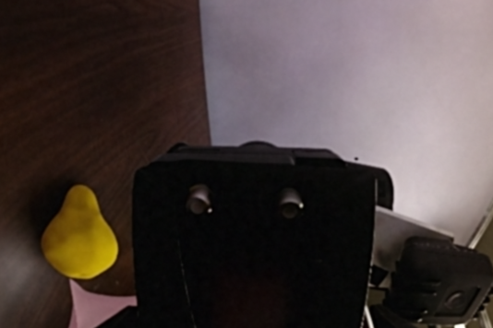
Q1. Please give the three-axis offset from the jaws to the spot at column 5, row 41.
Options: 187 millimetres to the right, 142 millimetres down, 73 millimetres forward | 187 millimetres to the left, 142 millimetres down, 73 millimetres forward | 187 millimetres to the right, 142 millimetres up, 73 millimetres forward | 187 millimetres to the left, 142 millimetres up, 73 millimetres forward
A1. 187 millimetres to the left, 142 millimetres up, 73 millimetres forward

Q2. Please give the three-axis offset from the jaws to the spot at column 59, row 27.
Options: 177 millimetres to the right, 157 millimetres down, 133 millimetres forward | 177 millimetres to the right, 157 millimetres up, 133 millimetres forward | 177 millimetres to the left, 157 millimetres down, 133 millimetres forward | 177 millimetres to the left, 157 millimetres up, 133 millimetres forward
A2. 177 millimetres to the left, 157 millimetres up, 133 millimetres forward

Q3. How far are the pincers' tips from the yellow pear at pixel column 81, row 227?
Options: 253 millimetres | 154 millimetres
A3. 154 millimetres

